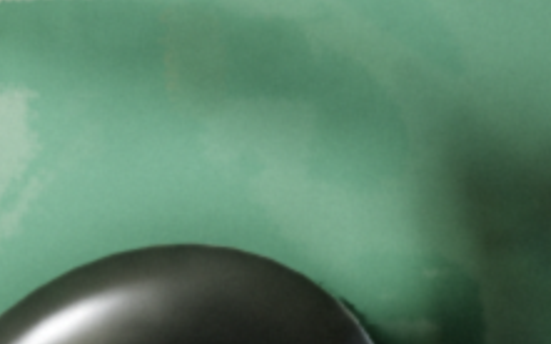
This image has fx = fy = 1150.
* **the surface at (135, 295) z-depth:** 4in
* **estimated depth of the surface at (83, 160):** 4in
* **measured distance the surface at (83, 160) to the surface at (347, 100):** 1in
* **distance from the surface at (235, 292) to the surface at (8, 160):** 1in
